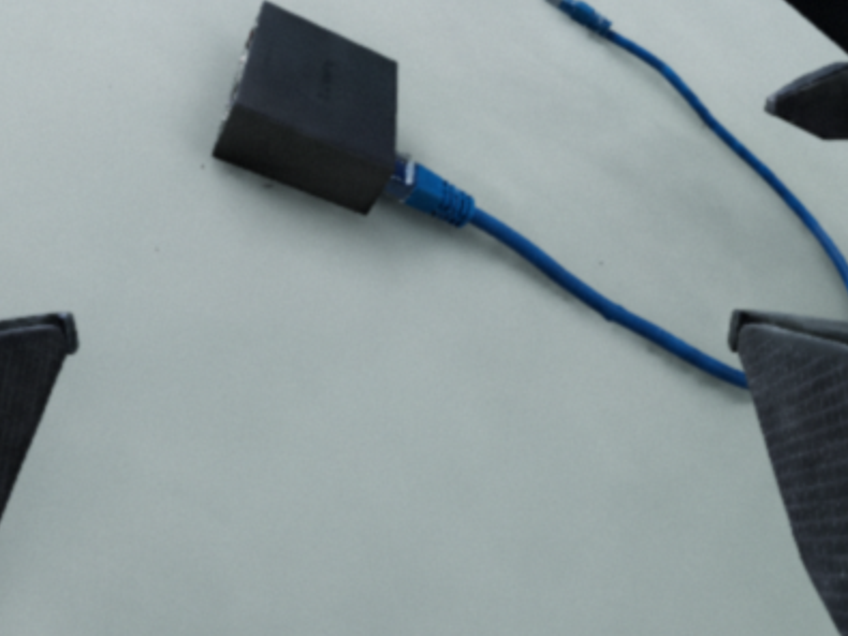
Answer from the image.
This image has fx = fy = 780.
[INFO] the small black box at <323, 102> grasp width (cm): 4.6
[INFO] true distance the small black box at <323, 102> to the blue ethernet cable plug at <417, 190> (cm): 3.6
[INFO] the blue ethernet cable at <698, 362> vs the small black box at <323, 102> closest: small black box
